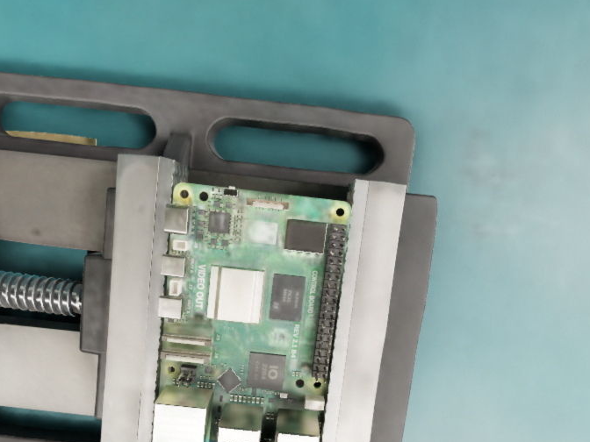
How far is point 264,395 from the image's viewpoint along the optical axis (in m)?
0.142

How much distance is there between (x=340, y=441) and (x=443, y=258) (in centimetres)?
9.5

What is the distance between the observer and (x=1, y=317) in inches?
6.88

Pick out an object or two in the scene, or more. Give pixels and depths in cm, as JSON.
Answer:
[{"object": "green circuit board", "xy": [262, 330], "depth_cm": 14.1}]

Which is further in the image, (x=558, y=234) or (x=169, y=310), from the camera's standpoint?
(x=558, y=234)

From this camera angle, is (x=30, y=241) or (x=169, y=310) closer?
(x=169, y=310)

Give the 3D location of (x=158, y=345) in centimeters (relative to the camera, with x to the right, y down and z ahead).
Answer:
(-4.4, 4.1, 13.9)

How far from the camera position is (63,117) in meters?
0.195

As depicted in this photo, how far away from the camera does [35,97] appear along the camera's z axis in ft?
0.608

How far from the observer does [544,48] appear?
19.6 cm

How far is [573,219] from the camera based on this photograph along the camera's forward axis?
0.196m

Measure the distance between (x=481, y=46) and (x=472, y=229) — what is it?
0.078 m

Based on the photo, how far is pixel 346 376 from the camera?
139mm

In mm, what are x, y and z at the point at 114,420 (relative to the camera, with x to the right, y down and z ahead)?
(-60, 66, 139)

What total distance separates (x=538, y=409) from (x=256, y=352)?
0.144m

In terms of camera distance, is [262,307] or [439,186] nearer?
[262,307]

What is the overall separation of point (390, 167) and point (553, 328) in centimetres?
10.6

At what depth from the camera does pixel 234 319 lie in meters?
0.138
